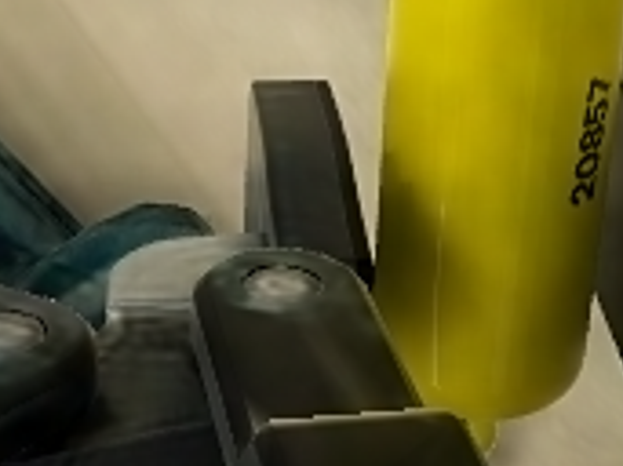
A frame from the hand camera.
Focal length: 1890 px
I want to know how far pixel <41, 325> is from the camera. 120 mm, roughly.
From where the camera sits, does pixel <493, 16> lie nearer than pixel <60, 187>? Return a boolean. True
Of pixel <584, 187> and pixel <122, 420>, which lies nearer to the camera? It looks like pixel <122, 420> is nearer.
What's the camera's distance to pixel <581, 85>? Maybe 149 mm.
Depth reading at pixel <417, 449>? 100 mm.
